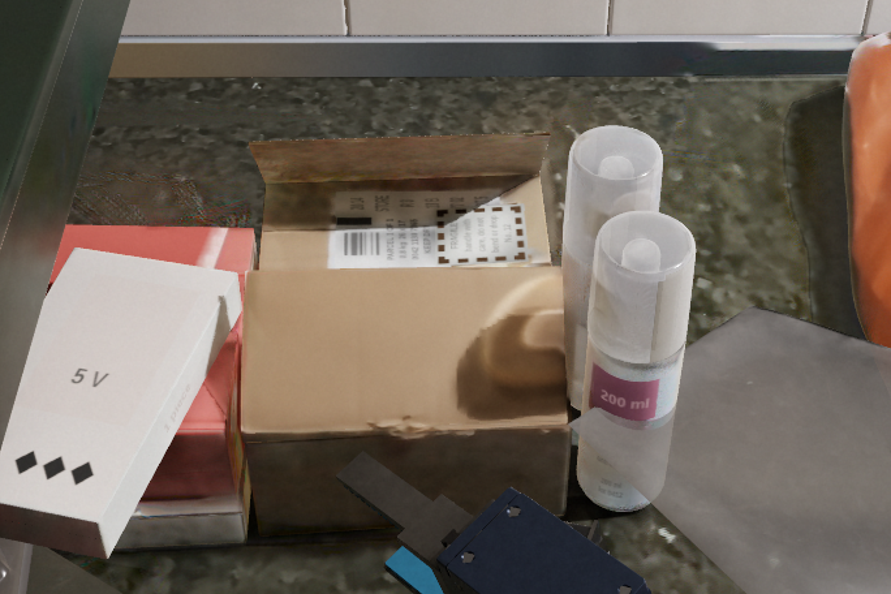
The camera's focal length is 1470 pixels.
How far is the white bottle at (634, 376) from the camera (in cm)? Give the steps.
Actual size ~ 5.1 cm
Edges: (585, 372), (679, 380)
Apparent size = sqrt((679 - 585)**2 + (380 - 372)**2) = 94 px
Depth = focal length * actual size / apparent size = 1470 * 5.1 / 94 = 79.8 cm
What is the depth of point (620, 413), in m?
0.782
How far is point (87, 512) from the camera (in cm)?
68.6
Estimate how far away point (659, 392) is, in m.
0.775
